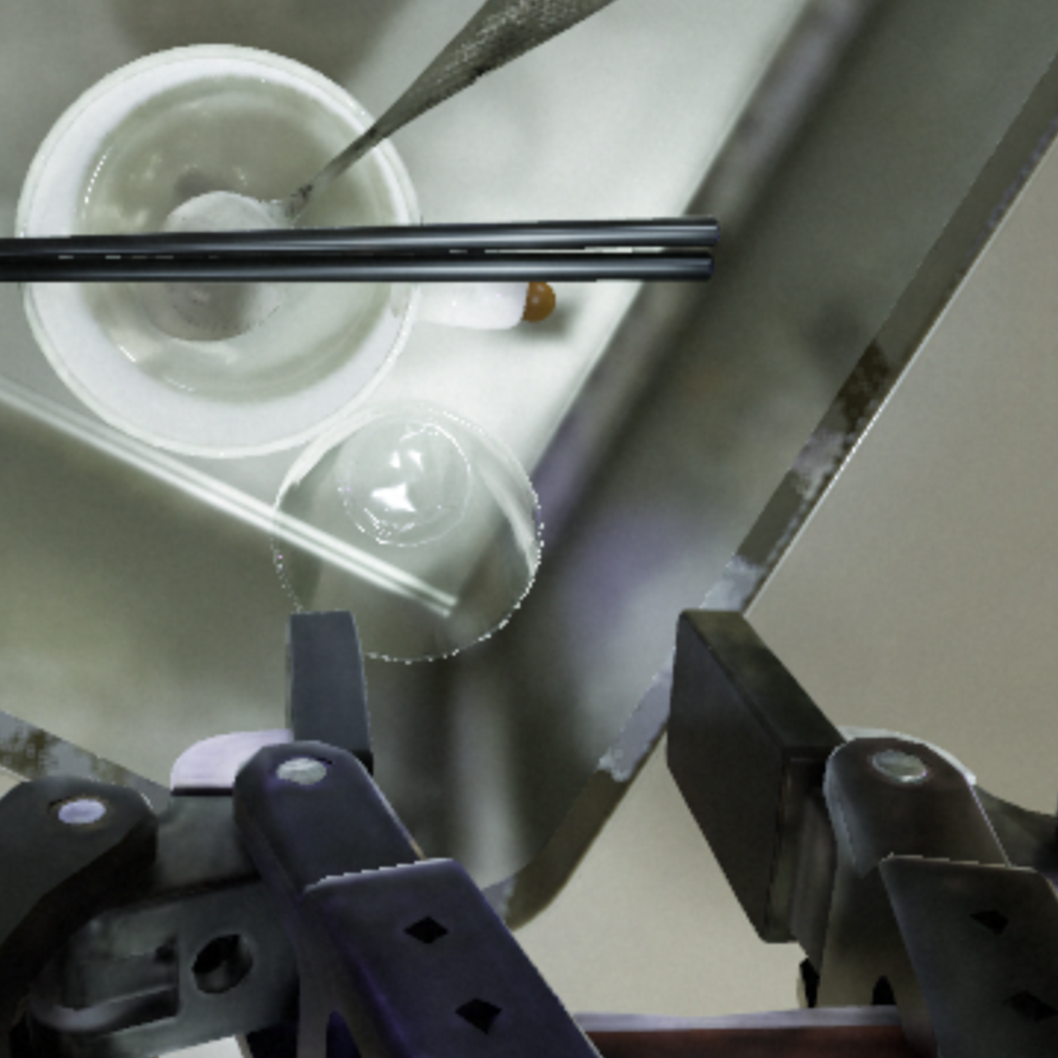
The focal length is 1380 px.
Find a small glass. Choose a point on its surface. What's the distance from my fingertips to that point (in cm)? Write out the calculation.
Where the fingertips would meet: at (507, 681), depth ~ 16.9 cm
Small glass: at (404, 565), depth ~ 44.2 cm
Ahead = object depth - fingertip depth = 44.2 - 16.9 = 27.3 cm
Right of the fingertips ~ -0.4 cm
Down from the fingertips ~ 0.9 cm
Total distance = sqrt(ahead**2 + right**2 + down**2) = sqrt(27.3**2 + (-0.4)**2 + 0.9**2) = 27.3 cm
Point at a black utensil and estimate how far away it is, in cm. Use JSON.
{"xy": [263, 271], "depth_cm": 36.1}
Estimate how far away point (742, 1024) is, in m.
0.094
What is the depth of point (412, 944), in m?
0.089
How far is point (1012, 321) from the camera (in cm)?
25.9
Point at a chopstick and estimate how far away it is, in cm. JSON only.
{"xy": [568, 239], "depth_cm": 35.8}
